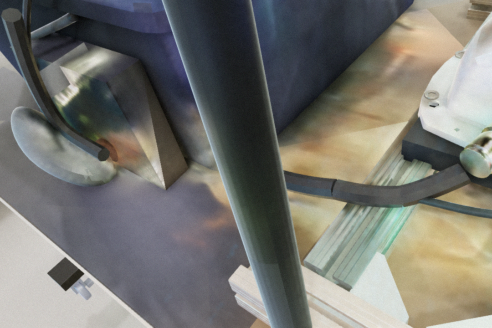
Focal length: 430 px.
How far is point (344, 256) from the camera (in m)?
0.311
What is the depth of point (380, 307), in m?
0.272
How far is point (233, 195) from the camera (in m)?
0.172
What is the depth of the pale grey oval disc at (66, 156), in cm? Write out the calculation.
True size ≈ 11.1 cm
Endpoints: (10, 120), (107, 183)
Size in pixels = sqrt((107 - 10)^2 + (183 - 120)^2) = 116 px
Depth = focal length * true size / size in pixels = 430 * 11.1 / 116 = 41.1 cm
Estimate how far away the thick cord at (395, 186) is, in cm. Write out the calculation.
True size ≈ 12.9 cm
Endpoints: (288, 191), (468, 184)
Size in pixels = sqrt((468 - 288)^2 + (191 - 184)^2) = 180 px
Depth = focal length * true size / size in pixels = 430 * 12.9 / 180 = 30.8 cm
